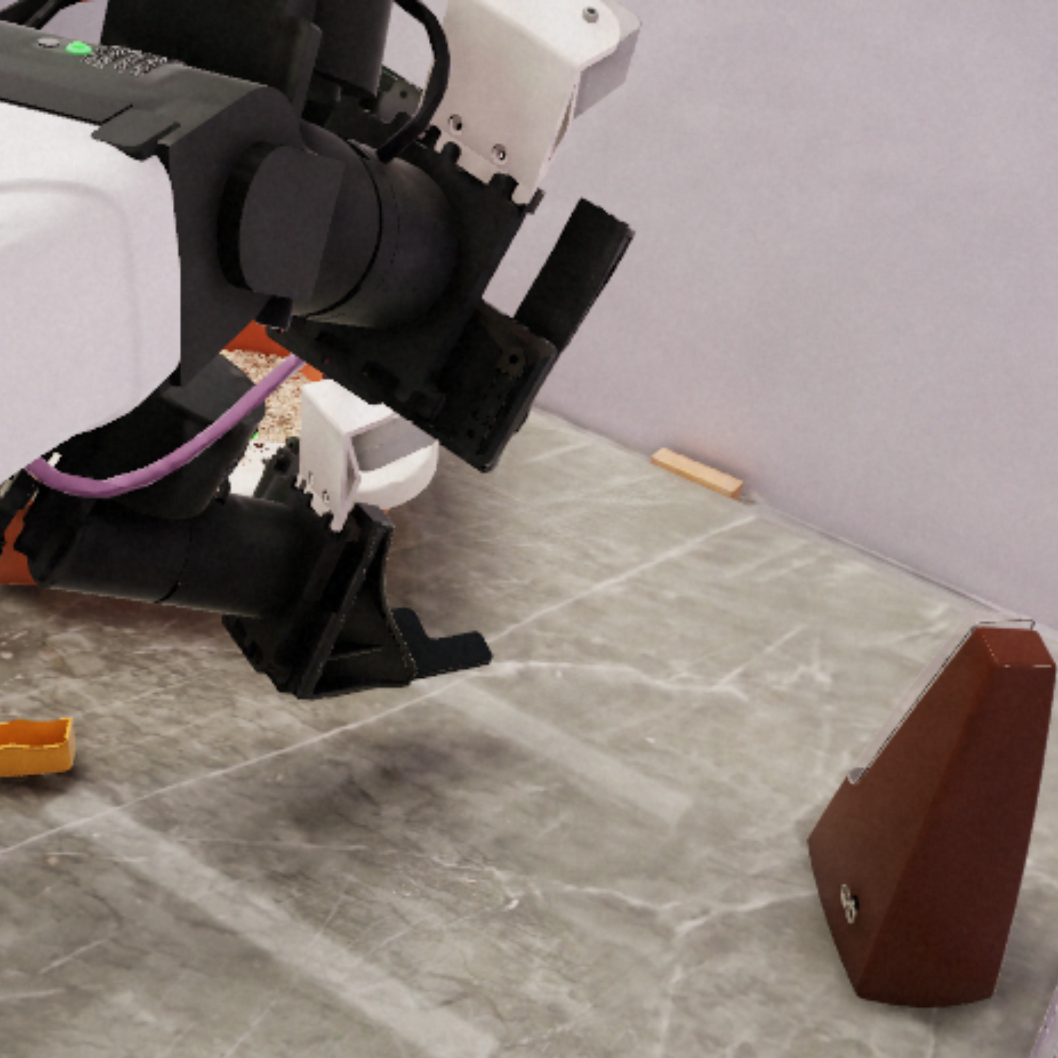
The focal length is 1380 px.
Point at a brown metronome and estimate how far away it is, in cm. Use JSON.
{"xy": [949, 837], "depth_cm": 65.6}
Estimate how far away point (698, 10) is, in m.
0.953
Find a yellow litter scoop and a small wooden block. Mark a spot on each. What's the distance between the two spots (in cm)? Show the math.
Yellow litter scoop: pixel (42, 739), depth: about 72.3 cm
Small wooden block: pixel (684, 465), depth: about 109.0 cm
Offset in the image plane: about 37.1 cm
Depth offset = 109.0 - 72.3 = 36.7 cm
Total distance = sqrt(offset in the image plane^2 + depth offset^2) = sqrt(37.1^2 + 36.7^2) = 52.2 cm
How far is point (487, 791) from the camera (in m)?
0.769
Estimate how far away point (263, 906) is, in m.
0.678
